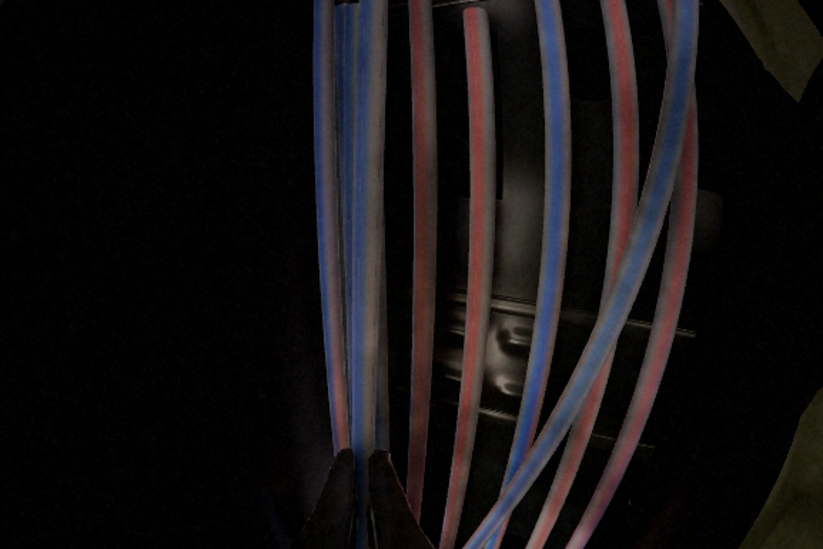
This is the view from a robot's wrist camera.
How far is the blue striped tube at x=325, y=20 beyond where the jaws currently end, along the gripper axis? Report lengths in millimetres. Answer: Approximately 39 mm.
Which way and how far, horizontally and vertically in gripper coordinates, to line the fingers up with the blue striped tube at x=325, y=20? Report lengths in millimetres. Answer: 9 mm to the left, 114 mm up.
